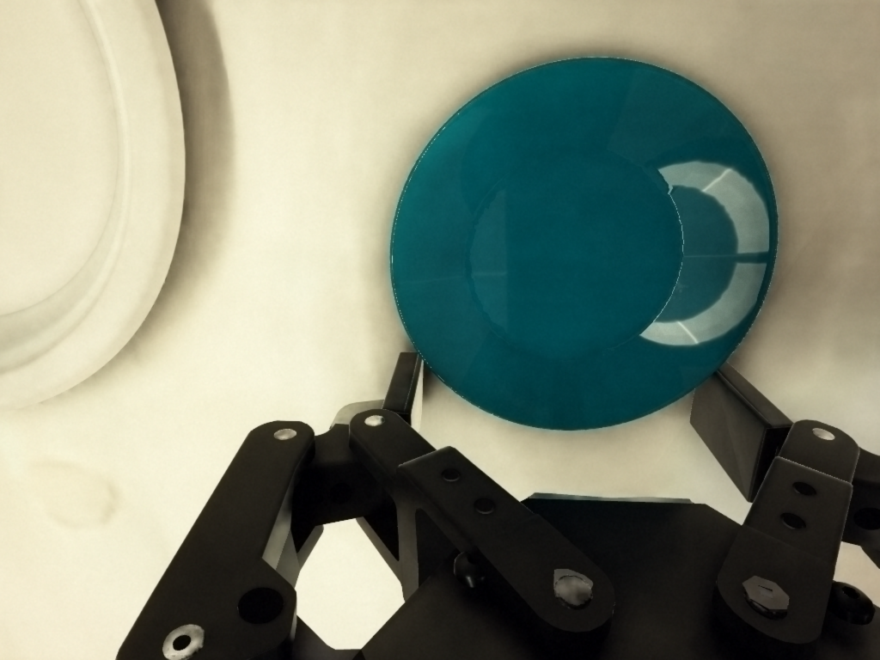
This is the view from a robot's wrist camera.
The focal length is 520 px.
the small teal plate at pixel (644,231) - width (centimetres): 10
